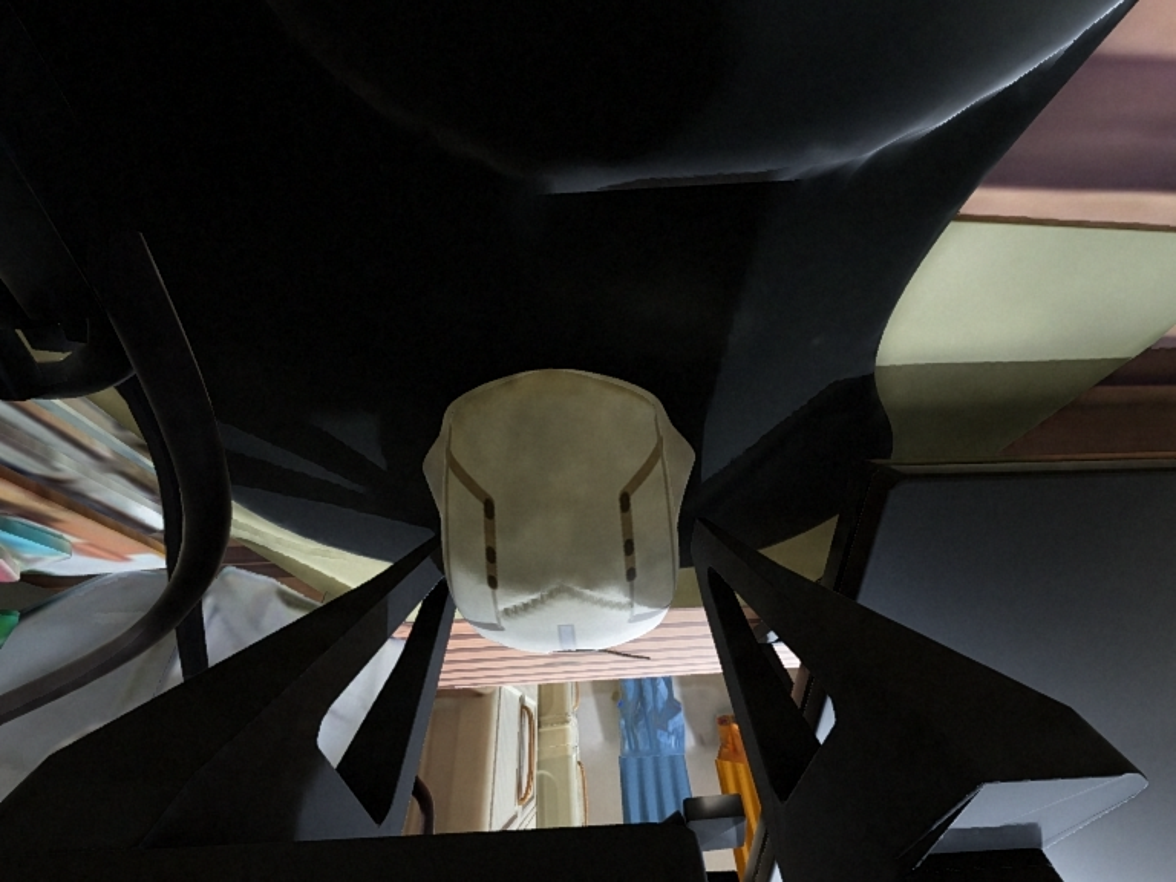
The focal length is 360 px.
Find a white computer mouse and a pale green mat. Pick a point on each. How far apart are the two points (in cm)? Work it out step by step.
White computer mouse: pixel (509, 480), depth ≈ 6.5 cm
Pale green mat: pixel (986, 285), depth ≈ 6.3 cm
Difference in the image plane ≈ 9.2 cm
Depth difference = 6.5 - 6.3 = 0.2 cm
Total distance = sqrt(difference in the image plane^2 + depth difference^2) = sqrt(9.2^2 + 0.2^2) = 9.2 cm
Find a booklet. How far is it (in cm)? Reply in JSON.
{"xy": [66, 434], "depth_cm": 6.8}
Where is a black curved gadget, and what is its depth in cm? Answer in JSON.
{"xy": [147, 299], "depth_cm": 2.8}
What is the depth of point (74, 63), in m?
0.037
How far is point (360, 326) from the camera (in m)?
0.061
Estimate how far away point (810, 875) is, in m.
0.063
